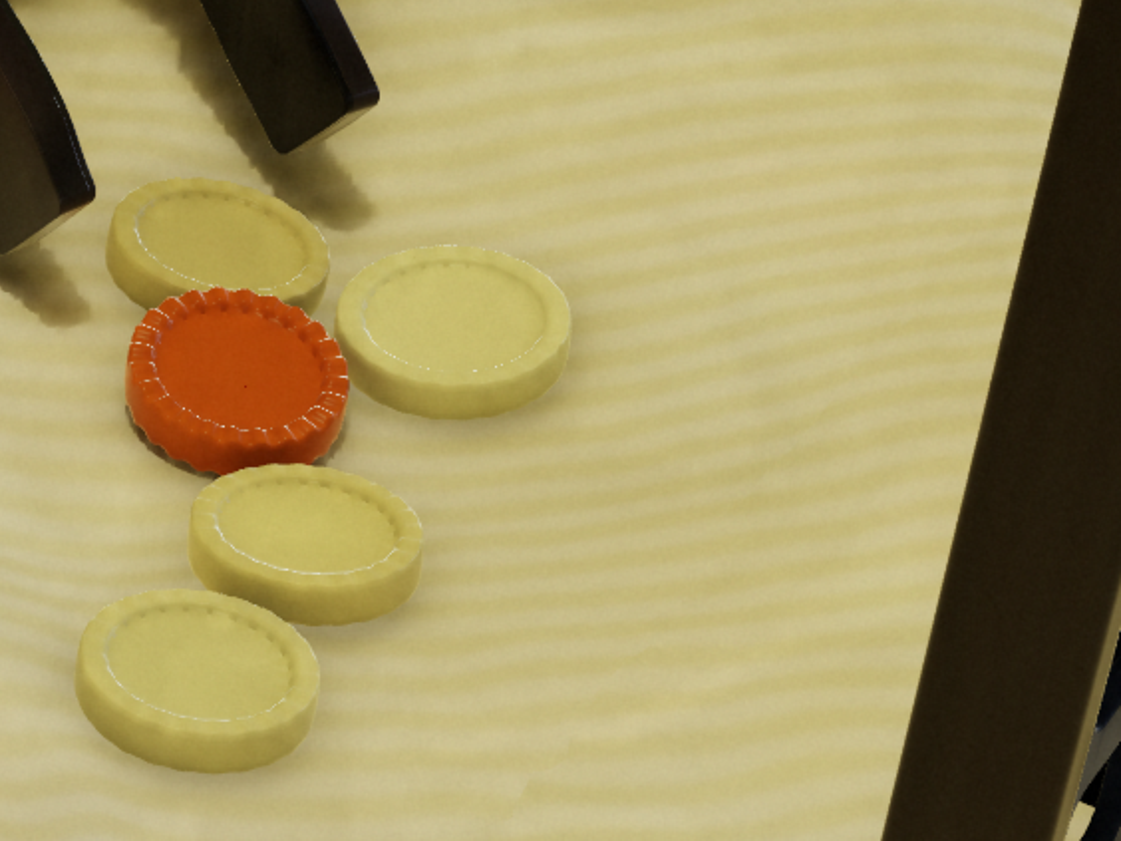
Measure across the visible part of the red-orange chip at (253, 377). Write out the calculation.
Actual span: about 3.2 cm
Edge pixels: (125, 390), (347, 369)
Apparent span = sqrt((347 - 125)^2 + (390 - 369)^2) = 223 px
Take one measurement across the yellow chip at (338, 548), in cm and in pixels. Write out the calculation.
Actual span: about 3.2 cm
Edge pixels: (188, 530), (423, 559)
Apparent span = sqrt((423 - 188)^2 + (559 - 530)^2) = 237 px
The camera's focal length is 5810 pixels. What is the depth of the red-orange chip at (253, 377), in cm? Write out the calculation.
Depth = focal length * actual span / apparent span = 5810 * 3.2 / 223 = 83.4 cm
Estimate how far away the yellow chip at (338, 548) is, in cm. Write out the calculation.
Depth = focal length * actual span / apparent span = 5810 * 3.2 / 237 = 78.4 cm
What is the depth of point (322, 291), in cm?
83.5
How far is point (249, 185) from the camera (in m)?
0.859
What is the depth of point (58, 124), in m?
0.811
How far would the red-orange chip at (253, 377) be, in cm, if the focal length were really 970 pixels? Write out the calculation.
Depth = focal length * actual span / apparent span = 970 * 3.2 / 223 = 13.9 cm
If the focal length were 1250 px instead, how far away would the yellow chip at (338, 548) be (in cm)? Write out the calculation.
Depth = focal length * actual span / apparent span = 1250 * 3.2 / 237 = 16.9 cm
